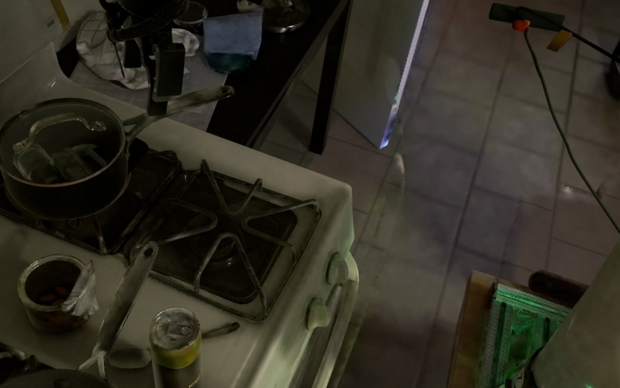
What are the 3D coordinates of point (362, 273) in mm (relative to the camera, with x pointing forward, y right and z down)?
(2079, 167, 254)

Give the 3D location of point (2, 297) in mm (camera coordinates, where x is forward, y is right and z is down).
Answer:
(871, -411, 138)

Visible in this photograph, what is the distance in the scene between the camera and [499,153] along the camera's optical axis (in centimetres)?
253.6

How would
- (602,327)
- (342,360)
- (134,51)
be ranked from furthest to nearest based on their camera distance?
1. (342,360)
2. (134,51)
3. (602,327)

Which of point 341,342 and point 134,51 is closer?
point 134,51

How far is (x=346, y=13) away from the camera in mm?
1975

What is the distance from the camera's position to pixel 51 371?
28.51 inches

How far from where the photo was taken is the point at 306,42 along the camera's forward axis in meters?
1.62

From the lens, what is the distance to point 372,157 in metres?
2.44

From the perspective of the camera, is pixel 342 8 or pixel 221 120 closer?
pixel 221 120

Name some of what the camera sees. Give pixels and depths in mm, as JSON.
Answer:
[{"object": "open can", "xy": [54, 270], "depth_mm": 865}, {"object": "steel spoon", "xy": [136, 362], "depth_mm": 826}, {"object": "drink can", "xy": [183, 369], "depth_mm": 718}, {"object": "grate", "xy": [264, 312], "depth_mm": 876}, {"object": "pot", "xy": [73, 197], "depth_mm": 854}, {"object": "frying pan", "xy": [50, 379], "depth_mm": 730}]

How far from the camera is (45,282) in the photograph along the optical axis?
870 mm

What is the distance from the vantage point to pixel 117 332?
745mm

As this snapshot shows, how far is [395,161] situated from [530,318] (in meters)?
1.37

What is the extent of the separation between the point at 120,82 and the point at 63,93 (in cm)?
29.8

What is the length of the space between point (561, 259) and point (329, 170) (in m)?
0.85

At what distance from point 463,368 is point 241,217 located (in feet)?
1.45

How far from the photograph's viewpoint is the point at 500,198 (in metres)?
2.37
